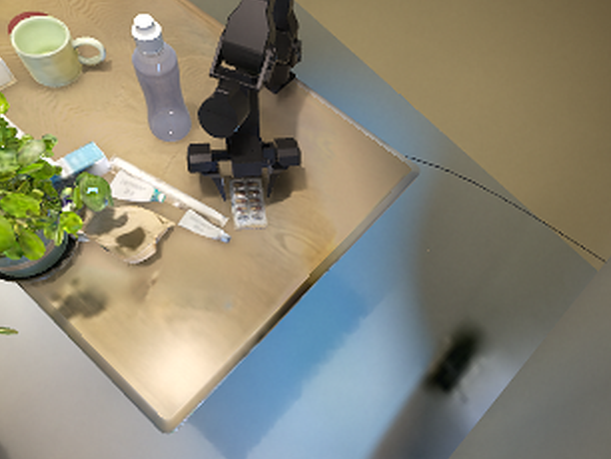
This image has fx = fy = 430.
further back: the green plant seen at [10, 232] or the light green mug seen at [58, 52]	the light green mug
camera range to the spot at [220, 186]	74 centimetres
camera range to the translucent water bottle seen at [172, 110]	74 centimetres
